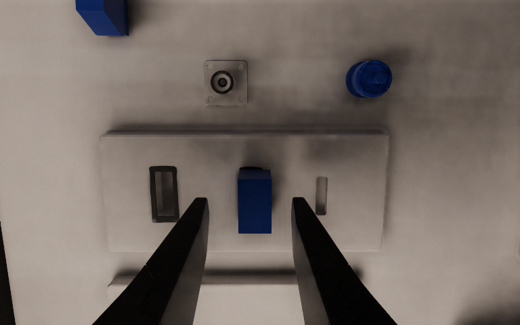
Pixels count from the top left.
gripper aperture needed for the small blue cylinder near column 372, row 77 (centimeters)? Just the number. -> 1.8
